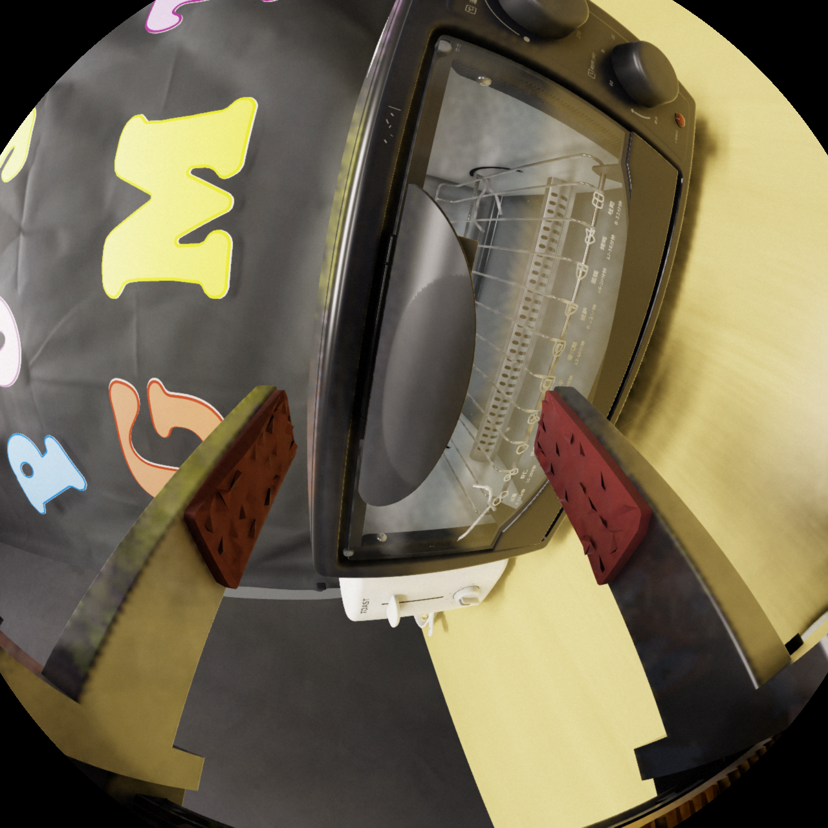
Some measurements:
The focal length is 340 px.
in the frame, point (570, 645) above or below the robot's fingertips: below
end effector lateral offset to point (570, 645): 13.3 cm right
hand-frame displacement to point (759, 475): 17.7 cm right, 4.1 cm down, 1.2 cm forward
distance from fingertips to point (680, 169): 20.6 cm
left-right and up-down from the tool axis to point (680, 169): 15.0 cm right, 10.6 cm up
